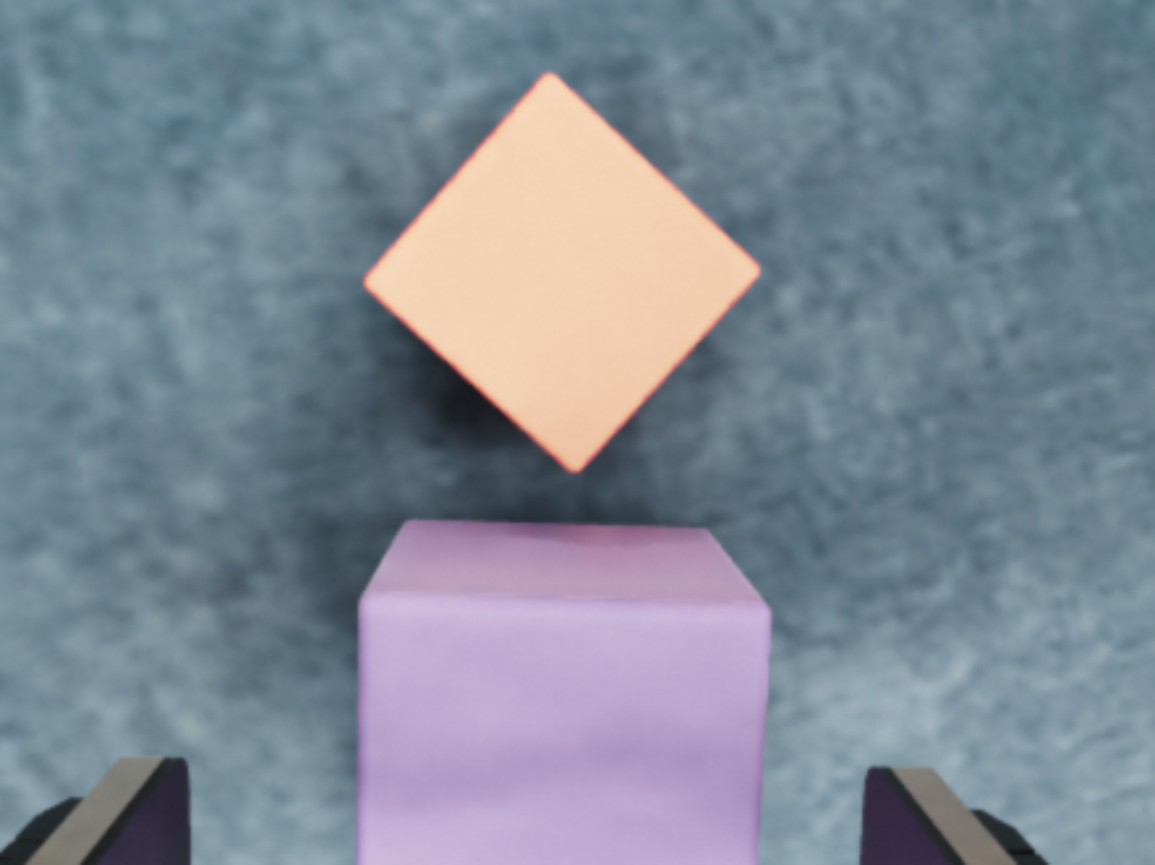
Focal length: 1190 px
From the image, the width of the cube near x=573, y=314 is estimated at 3.8 cm.
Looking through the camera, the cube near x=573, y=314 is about 15.4 cm away.
